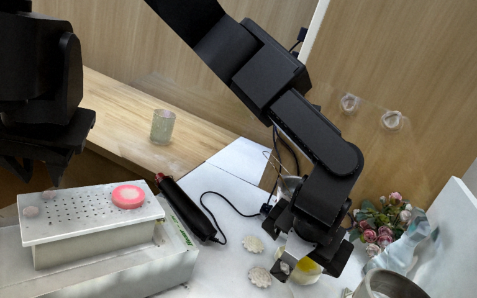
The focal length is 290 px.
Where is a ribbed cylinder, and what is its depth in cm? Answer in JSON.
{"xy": [161, 133], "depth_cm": 88.7}
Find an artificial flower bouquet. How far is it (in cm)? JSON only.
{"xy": [379, 238], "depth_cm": 63.2}
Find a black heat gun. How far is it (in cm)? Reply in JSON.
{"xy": [180, 197], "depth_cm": 63.3}
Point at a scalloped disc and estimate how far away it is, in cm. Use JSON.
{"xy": [264, 278], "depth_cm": 54.1}
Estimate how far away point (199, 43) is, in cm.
50.6
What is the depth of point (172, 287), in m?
0.481
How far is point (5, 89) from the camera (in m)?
0.196
